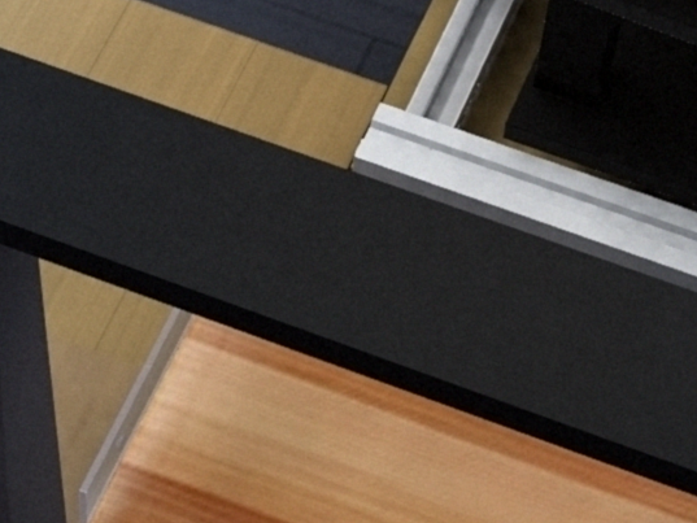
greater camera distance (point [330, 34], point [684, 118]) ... point [330, 34]
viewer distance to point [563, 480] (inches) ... 46.8
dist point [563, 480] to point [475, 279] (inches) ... 15.3
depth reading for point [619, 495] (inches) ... 46.7
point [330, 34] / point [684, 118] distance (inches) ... 27.5
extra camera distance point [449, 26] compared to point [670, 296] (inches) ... 25.6
